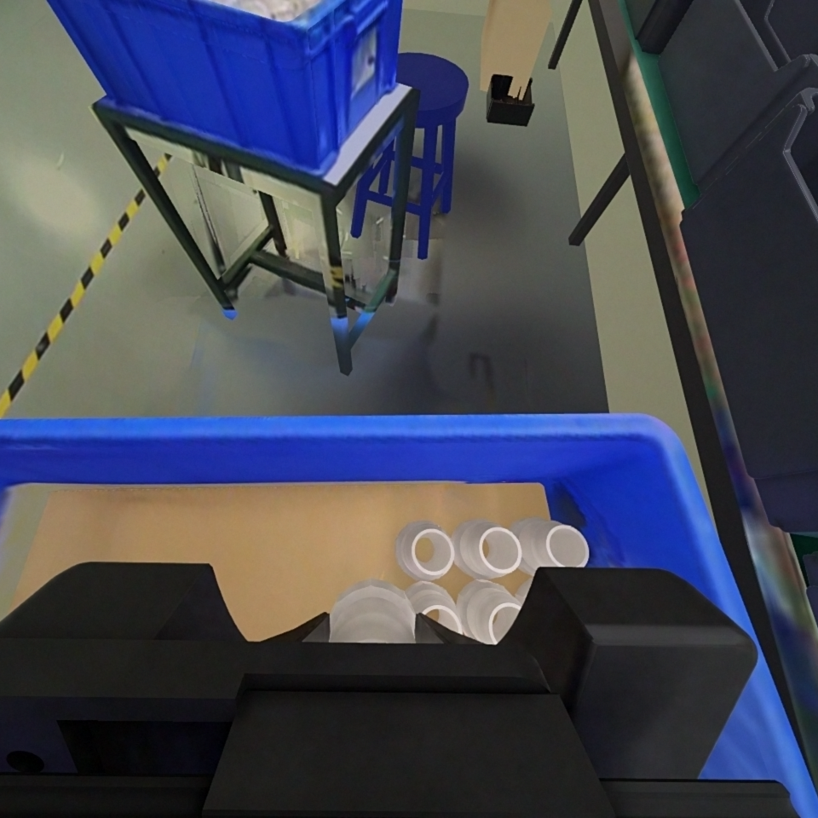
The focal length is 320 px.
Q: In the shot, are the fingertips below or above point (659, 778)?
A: The fingertips appear above point (659, 778) in the shot.
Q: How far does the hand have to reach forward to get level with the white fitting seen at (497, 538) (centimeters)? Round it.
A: 10 centimetres along the approach axis.
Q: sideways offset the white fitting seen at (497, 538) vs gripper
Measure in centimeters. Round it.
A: 9 centimetres right to line up with the white fitting seen at (497, 538).
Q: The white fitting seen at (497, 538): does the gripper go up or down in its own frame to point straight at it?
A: For pointing at the white fitting seen at (497, 538), the required vertical shift in the gripper's own frame is down.
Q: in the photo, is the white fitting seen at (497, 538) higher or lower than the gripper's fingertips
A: The white fitting seen at (497, 538) is higher in the photo.
